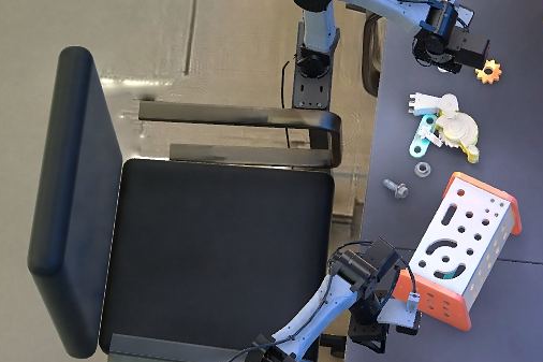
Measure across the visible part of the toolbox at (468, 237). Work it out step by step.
Physical span: about 28.4 cm
Edge pixels: (431, 315), (493, 188)
Apparent span = sqrt((493 - 431)^2 + (315 - 188)^2) = 141 px
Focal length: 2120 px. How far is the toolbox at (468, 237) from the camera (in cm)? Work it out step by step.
Distance from the camera = focal length * physical span / apparent span = 2120 * 28.4 / 141 = 427.0 cm
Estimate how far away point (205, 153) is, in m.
4.597
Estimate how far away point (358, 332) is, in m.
3.950
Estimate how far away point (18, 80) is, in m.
5.238
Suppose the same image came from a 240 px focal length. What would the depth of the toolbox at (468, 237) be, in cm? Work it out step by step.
Distance from the camera = focal length * physical span / apparent span = 240 * 28.4 / 141 = 48.3 cm
